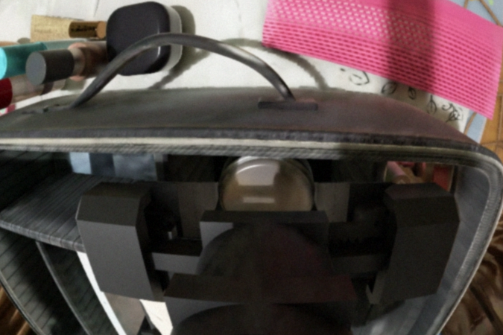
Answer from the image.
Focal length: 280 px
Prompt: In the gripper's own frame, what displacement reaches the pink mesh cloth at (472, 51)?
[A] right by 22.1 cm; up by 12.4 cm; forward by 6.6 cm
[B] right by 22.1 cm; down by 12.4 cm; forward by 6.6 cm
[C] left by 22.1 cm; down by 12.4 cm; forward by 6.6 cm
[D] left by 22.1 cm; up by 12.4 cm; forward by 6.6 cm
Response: A

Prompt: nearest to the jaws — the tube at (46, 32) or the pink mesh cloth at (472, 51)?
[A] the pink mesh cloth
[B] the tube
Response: A

